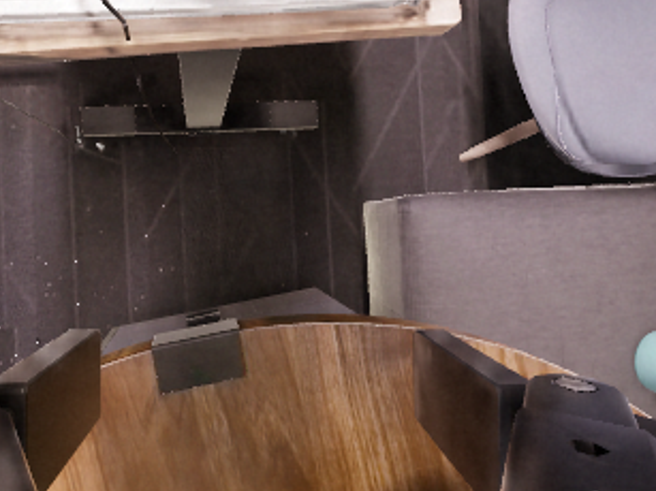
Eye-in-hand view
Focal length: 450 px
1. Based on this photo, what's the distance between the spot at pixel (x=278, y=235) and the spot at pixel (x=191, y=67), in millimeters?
approx 731 mm
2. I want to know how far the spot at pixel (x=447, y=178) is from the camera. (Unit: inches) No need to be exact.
It's 59 in away.
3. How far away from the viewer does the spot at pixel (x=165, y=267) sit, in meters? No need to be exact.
Approximately 1.25 m.
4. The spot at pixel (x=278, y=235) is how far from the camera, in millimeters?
It's 1342 mm away.
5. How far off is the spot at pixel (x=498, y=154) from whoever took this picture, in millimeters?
1538 mm, roughly.
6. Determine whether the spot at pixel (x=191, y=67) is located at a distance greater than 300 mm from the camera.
Yes.
